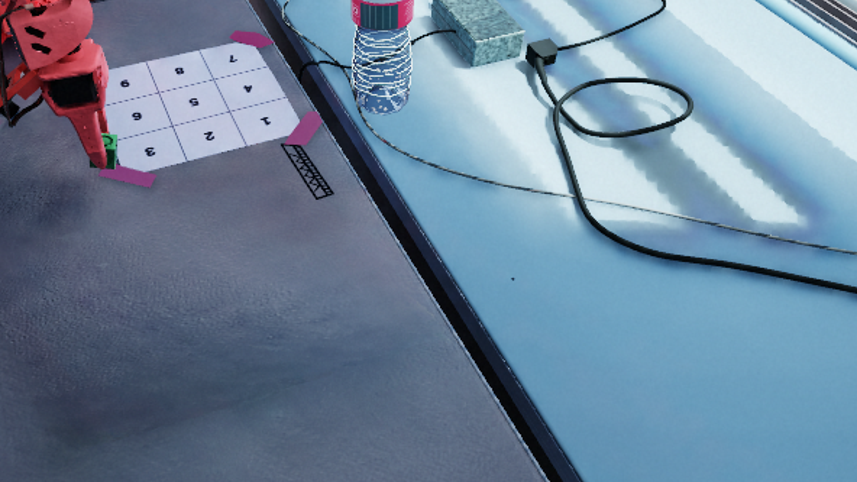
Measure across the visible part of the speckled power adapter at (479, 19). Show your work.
Actual span ≈ 7.5 cm
Endpoints: (452, 43), (499, 4)
Apparent span = √((499 − 452)² + (43 − 4)²) = 61 px
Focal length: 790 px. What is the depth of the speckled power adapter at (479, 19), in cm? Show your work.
Depth = focal length × actual span / apparent span = 790 × 7.5 / 61 = 97.1 cm
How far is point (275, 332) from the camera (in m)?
0.626
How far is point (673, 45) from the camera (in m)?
0.980
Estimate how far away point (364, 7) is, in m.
0.782
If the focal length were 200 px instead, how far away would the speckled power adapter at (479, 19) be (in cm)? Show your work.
Depth = focal length × actual span / apparent span = 200 × 7.5 / 61 = 24.6 cm
